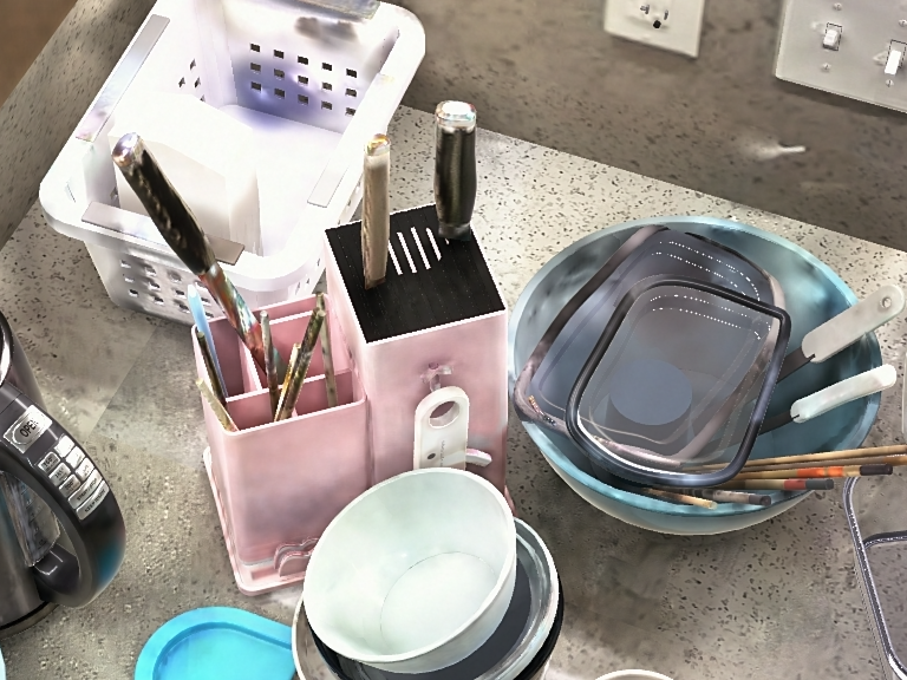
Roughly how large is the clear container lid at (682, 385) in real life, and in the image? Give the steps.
True span ≈ 12.9 cm
Edge pixels: (590, 352), (764, 415)
Apparent span = sqrt((764 - 590)^2 + (415 - 352)^2) = 185 px
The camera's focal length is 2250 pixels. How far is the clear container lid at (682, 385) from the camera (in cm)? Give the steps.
Depth = focal length * true span / apparent span = 2250 * 12.9 / 185 = 156.9 cm
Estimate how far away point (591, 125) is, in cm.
179.9
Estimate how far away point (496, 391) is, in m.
1.512
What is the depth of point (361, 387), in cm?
148.8
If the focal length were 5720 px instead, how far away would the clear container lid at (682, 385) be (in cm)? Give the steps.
Depth = focal length * true span / apparent span = 5720 * 12.9 / 185 = 398.9 cm
